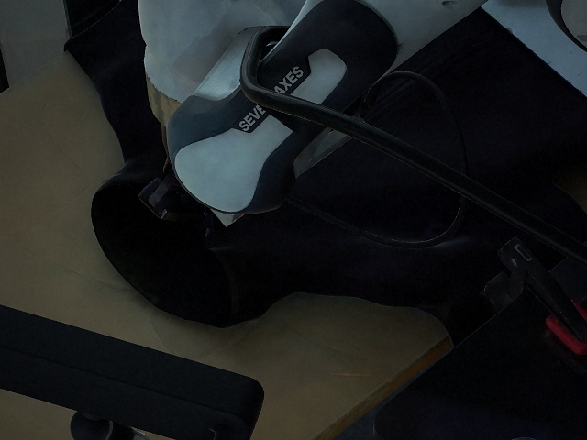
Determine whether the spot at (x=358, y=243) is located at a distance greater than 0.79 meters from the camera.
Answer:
yes
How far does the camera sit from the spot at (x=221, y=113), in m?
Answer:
1.34 meters
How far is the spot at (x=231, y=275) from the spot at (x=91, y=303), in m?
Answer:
0.14 meters
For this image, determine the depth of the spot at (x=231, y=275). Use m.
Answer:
1.65 meters
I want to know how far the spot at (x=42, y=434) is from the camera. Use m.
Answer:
1.64 meters
